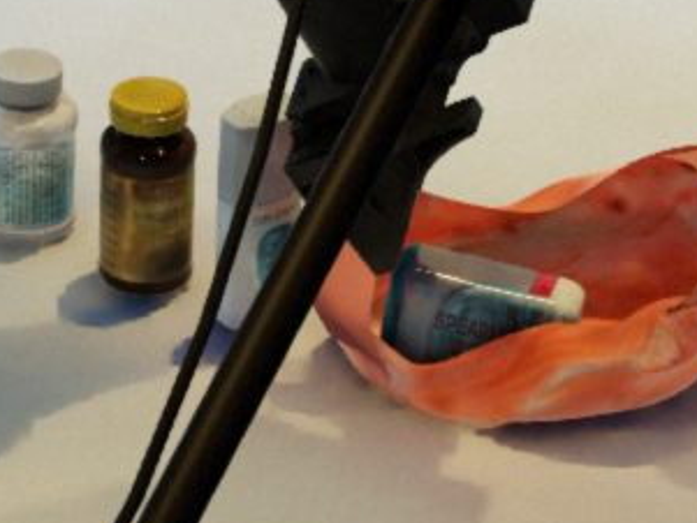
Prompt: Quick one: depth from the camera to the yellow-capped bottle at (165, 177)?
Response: 9.9 feet

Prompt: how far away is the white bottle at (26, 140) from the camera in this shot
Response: 10.0 feet

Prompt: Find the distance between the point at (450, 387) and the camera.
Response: 9.7 feet

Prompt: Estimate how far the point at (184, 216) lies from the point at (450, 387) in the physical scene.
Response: 0.6 feet

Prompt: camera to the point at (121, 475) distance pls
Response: 9.5 feet

